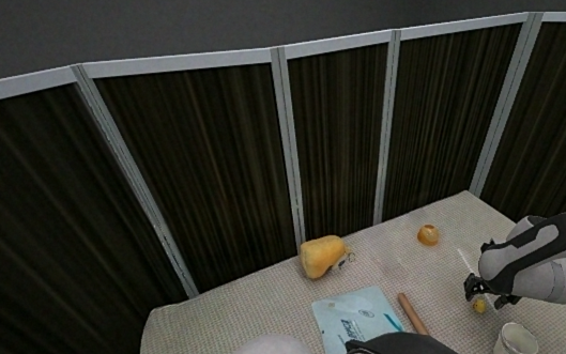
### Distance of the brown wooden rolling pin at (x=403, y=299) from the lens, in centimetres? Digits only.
80.3

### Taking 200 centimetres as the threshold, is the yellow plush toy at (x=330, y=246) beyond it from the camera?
no

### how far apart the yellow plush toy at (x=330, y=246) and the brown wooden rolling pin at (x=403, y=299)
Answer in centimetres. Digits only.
27.9

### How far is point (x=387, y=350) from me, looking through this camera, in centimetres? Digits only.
17.1

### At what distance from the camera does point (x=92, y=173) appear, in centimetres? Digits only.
78.9

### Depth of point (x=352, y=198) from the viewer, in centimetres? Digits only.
112.2

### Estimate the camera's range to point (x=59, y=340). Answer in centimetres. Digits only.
87.8

